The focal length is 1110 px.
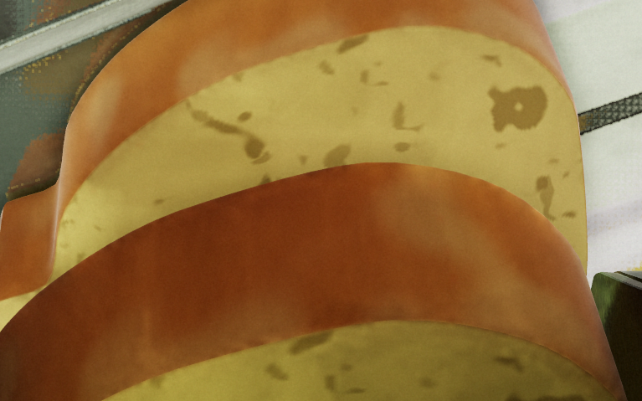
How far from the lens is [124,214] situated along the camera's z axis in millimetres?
159

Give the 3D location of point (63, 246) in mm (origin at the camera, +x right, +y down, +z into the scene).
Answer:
(-38, 7, 162)

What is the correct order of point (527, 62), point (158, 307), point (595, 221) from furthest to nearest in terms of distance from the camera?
1. point (595, 221)
2. point (527, 62)
3. point (158, 307)

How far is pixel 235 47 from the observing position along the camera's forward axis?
0.491ft

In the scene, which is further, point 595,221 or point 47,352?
point 595,221

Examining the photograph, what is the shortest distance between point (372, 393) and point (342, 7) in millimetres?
60

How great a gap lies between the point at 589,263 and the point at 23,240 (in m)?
0.10

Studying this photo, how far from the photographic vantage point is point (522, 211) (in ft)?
0.39

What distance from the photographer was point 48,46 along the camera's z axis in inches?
6.47

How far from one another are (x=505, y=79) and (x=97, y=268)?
0.06m

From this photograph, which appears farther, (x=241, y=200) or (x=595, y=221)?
(x=595, y=221)

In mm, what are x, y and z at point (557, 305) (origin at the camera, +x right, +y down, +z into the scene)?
(23, 10, 111)

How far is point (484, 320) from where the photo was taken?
0.10 metres

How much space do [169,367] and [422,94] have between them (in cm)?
6.1

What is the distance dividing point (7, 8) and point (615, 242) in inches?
4.35

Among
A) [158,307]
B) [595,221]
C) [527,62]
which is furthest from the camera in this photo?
[595,221]

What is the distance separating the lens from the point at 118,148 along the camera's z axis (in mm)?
153

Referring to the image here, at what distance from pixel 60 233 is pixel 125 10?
34 mm

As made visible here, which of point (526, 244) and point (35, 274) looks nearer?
point (526, 244)

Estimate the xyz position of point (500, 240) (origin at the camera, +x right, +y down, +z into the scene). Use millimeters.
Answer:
(18, 4, 113)

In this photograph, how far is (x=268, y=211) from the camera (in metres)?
0.12

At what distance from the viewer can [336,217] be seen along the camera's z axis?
113mm

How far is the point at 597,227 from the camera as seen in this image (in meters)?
0.20
